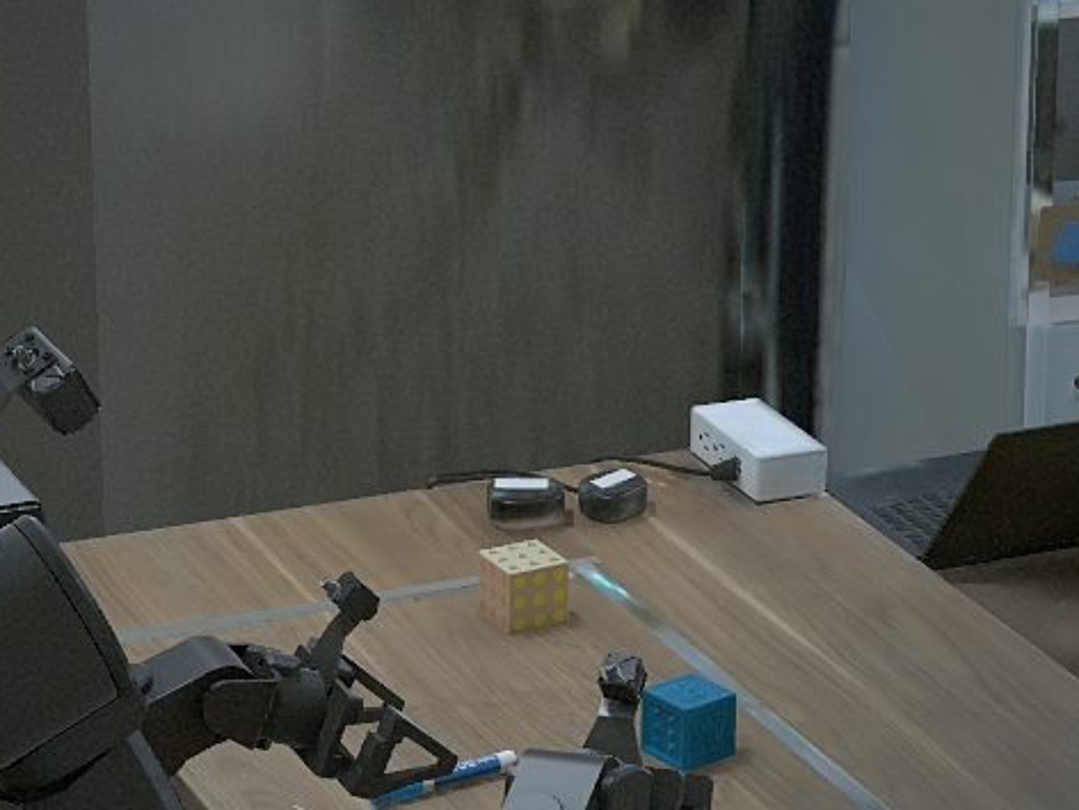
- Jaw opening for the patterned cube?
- Looks like 0.08 metres.
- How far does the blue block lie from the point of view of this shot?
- Around 3.54 metres.
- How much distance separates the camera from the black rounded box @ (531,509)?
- Approximately 4.00 metres.
